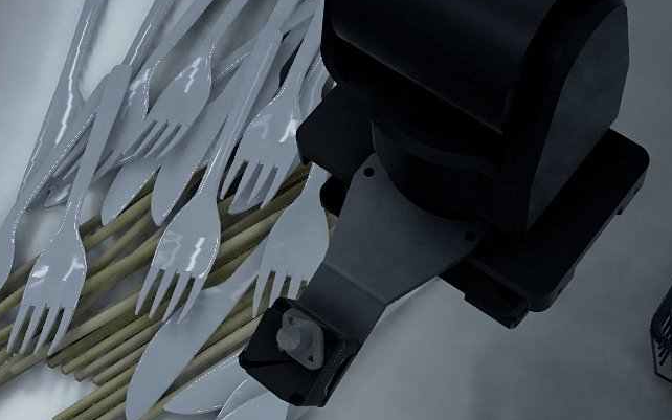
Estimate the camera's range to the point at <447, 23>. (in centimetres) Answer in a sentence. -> It's 34.7 cm away.
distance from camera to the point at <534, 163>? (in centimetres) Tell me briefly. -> Estimated at 37.1 cm.
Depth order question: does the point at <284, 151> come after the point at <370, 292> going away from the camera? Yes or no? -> Yes
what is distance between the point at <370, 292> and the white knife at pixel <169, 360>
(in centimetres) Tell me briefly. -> Roughly 18.2 cm in a straight line.
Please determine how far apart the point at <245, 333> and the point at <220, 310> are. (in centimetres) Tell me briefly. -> Close to 1.5 cm.
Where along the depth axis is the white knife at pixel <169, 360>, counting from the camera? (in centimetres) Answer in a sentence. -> I'd say 57.5 cm.
